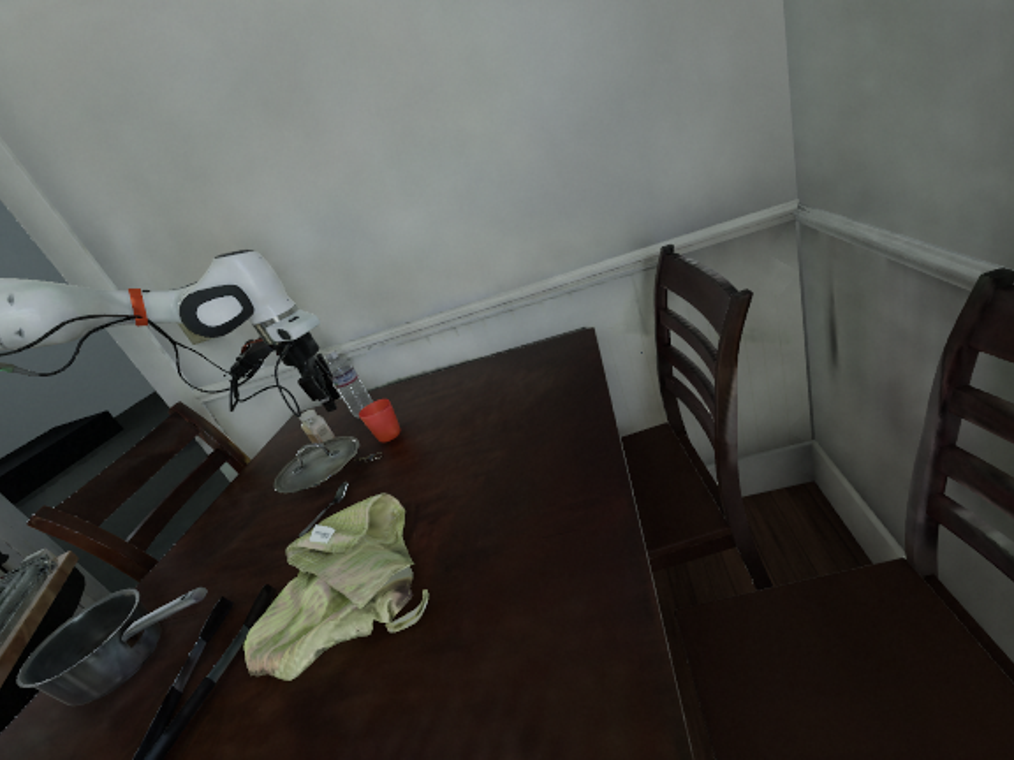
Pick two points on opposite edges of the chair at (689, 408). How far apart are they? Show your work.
True size ≈ 66.3 cm
Endpoints: (679, 255), (700, 557)
Apparent size = √((700 − 679)² + (557 − 255)²) = 303 px
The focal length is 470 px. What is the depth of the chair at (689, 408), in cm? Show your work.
Distance = focal length × true size / apparent size = 470 × 66.3 / 303 = 102.8 cm
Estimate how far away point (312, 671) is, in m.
0.623
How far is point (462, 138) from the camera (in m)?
1.141
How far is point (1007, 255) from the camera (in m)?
0.622
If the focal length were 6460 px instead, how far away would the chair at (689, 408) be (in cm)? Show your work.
Distance = focal length × true size / apparent size = 6460 × 66.3 / 303 = 1413.5 cm
